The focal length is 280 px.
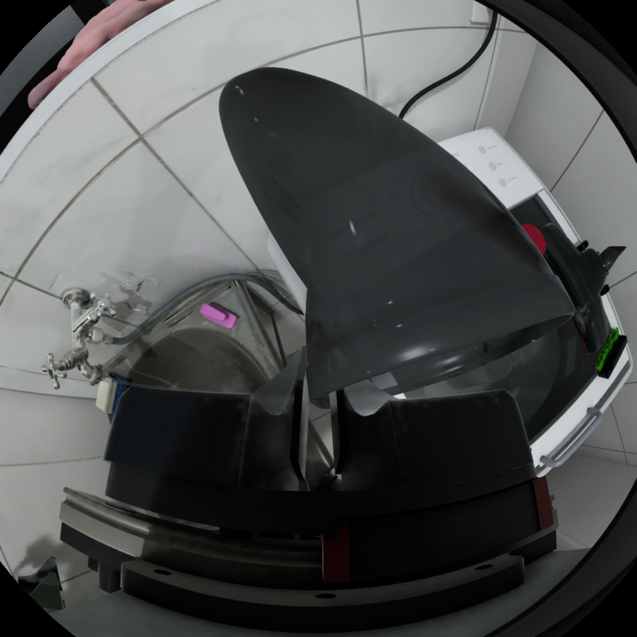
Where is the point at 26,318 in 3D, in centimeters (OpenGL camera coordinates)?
(-55.2, -0.1, -31.1)

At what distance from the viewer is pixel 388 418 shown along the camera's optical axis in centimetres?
3.3

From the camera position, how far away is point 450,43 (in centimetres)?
25.3

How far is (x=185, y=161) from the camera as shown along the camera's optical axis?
0.987ft

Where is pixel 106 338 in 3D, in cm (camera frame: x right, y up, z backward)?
(-39.3, -3.6, -40.4)

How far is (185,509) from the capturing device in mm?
23

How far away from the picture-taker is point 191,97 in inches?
8.85

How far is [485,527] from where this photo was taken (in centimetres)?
2.2

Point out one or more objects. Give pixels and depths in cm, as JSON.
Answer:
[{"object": "chrome tap", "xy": [95, 376], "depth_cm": 33.8}, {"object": "black cord", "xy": [412, 100], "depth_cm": 33.4}, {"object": "dark grey hollow container", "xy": [375, 244], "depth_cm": 7.9}, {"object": "hose", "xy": [150, 321], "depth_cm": 52.2}]

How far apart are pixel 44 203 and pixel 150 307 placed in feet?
1.125

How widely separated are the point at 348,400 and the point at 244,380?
657 millimetres

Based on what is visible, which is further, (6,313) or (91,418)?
(91,418)

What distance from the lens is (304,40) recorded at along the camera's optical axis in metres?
0.212

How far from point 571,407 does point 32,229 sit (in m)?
0.907

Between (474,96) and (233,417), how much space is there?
0.683 metres

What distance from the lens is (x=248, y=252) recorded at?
55.3cm

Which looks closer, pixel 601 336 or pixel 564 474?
pixel 601 336

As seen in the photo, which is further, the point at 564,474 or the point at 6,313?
the point at 564,474
